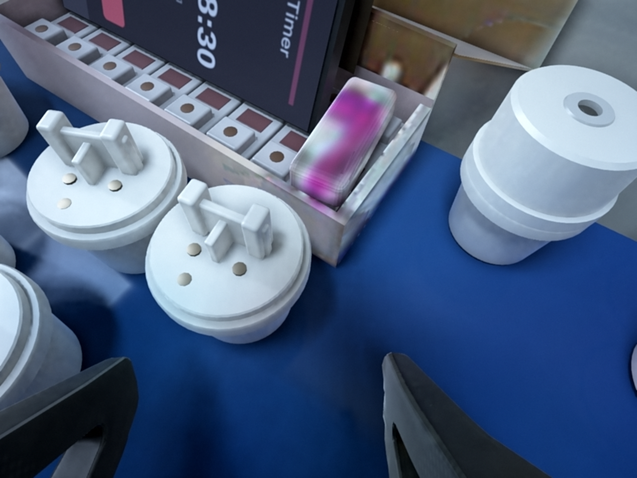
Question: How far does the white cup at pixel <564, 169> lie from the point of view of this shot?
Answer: Somewhere near 0.106m.

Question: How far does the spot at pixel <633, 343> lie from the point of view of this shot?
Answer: Somewhere near 0.146m.

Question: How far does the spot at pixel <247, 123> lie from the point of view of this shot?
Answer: Somewhere near 0.165m.

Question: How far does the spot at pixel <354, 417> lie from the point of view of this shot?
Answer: Somewhere near 0.128m.

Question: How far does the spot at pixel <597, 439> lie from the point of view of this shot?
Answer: Somewhere near 0.129m.

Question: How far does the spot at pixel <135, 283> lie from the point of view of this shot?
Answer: Somewhere near 0.149m.

